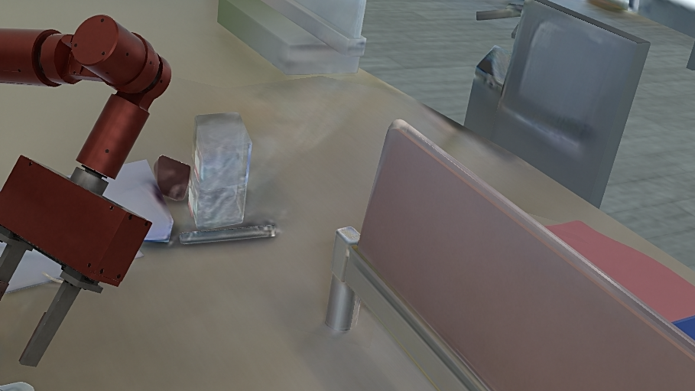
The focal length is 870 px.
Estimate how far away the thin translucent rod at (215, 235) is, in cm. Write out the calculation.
Real size ≈ 14.5 cm
Opposite edges: (179, 238), (276, 230)
Size in pixels = √((276 − 179)² + (238 − 230)²) = 97 px
Depth = focal length × real size ÷ size in pixels = 870 × 14.5 ÷ 97 = 130.1 cm
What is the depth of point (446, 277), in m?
0.916
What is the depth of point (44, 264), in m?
1.171
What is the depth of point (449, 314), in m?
0.918
